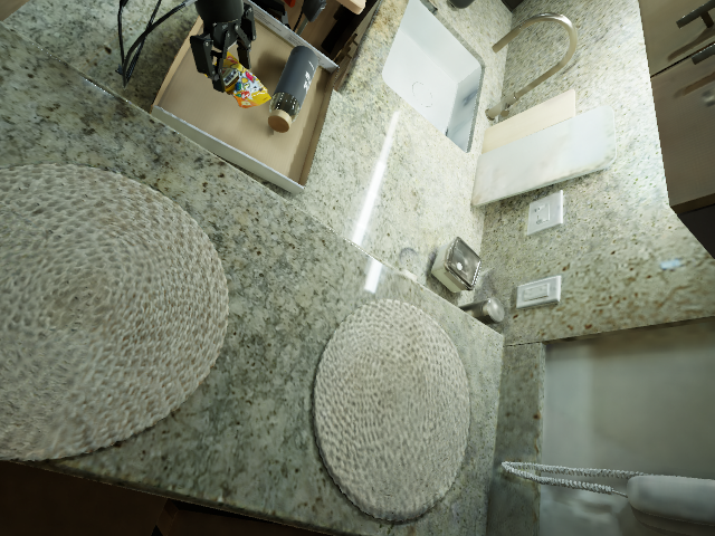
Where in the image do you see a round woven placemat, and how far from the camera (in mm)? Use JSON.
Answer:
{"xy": [391, 356], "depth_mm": 762}

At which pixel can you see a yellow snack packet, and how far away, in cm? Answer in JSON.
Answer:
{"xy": [246, 93], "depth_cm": 73.2}

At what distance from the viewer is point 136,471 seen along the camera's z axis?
0.492 meters

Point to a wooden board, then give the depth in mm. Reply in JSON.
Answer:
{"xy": [536, 114], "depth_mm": 1275}

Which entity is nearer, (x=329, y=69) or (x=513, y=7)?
(x=329, y=69)

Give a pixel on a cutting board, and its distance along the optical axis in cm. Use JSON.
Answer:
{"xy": [573, 150], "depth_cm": 106.8}

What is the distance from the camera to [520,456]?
0.802 meters

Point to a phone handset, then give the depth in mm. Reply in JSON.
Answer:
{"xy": [670, 489], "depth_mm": 548}

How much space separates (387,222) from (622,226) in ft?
1.774

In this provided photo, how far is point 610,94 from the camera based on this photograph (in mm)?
1091

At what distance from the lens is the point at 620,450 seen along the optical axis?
683 millimetres

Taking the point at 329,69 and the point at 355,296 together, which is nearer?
the point at 355,296

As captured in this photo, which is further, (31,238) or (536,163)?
(536,163)

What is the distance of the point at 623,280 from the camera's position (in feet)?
2.635

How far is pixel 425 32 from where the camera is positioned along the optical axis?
1554 mm

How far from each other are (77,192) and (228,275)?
0.231 metres

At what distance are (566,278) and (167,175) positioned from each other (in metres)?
0.872

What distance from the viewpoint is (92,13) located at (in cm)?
73.1

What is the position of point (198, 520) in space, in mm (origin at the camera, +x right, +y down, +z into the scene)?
(-318, 506, 771)

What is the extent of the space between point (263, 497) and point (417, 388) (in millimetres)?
347

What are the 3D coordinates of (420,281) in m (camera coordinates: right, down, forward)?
(0.169, 0.037, 1.036)

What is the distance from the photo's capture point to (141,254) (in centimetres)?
55.8

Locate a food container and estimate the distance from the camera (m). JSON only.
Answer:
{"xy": [467, 264], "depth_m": 1.058}
